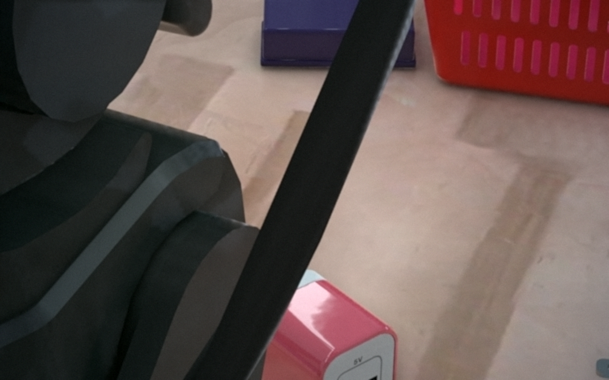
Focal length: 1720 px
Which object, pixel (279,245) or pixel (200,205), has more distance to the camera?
pixel (200,205)
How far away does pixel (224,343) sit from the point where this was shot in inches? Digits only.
6.8
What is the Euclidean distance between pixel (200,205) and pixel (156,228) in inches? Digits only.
0.5
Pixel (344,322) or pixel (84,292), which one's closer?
pixel (84,292)
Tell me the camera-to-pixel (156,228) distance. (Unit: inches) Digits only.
9.8
